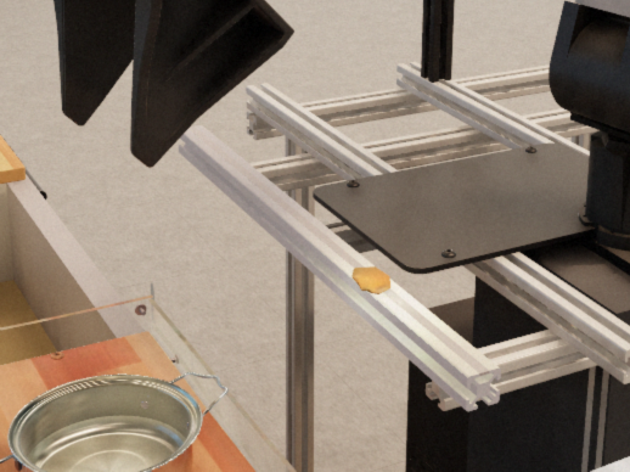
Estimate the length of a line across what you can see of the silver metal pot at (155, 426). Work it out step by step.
Actual span: about 9.8 cm
Edge pixels: (12, 422), (201, 422)
Span in the image = 201 - 12 = 189 px
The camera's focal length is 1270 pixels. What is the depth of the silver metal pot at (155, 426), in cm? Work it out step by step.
Distance = focal length * actual span / span in the image = 1270 * 9.8 / 189 = 65.9 cm
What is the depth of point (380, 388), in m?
1.74
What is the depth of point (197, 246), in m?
2.15
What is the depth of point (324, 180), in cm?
95.4
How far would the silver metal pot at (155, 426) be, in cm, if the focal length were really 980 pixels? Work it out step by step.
Distance = focal length * actual span / span in the image = 980 * 9.8 / 189 = 50.8 cm
